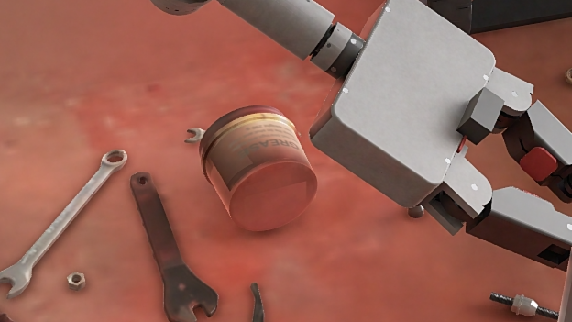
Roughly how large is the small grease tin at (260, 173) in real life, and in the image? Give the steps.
Physical span ≈ 12.5 cm
Edge pixels: (230, 112), (286, 223)
Span in the image = √((286 - 230)² + (223 - 112)²) = 124 px
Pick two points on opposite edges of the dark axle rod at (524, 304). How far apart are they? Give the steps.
Physical span ≈ 5.7 cm
Edge pixels: (489, 299), (550, 309)
Span in the image = √((550 - 489)² + (309 - 299)²) = 62 px
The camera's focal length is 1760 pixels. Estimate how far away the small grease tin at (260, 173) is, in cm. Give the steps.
Distance from the camera = focal length × physical span / span in the image = 1760 × 12.5 / 124 = 177.4 cm
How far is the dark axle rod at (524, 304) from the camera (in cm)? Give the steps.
Distance from the camera = focal length × physical span / span in the image = 1760 × 5.7 / 62 = 161.8 cm
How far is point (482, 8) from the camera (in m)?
1.952
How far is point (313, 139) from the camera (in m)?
1.500
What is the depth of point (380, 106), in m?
1.493
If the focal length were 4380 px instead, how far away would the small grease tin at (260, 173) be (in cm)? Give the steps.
Distance from the camera = focal length × physical span / span in the image = 4380 × 12.5 / 124 = 441.5 cm
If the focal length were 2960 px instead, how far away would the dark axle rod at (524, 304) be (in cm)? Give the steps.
Distance from the camera = focal length × physical span / span in the image = 2960 × 5.7 / 62 = 272.1 cm
